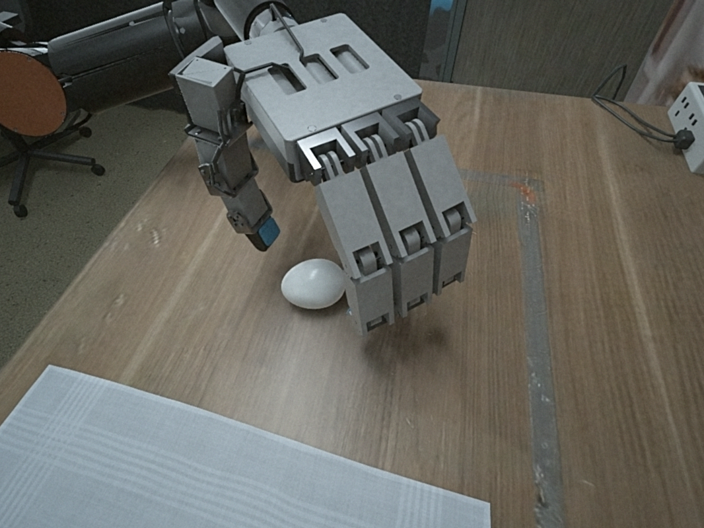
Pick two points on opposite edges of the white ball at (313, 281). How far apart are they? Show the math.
Real size: about 4.6 cm
Endpoints: (313, 259), (313, 308)
Size in the image = 308 - 259 = 49 px
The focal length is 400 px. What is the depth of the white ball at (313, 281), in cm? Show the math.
Depth = focal length * real size / size in the image = 400 * 4.6 / 49 = 37.6 cm
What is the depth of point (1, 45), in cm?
44.8
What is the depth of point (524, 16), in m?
1.587
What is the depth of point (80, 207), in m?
1.808
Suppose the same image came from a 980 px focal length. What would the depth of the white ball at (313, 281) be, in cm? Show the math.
Depth = focal length * real size / size in the image = 980 * 4.6 / 49 = 92.0 cm
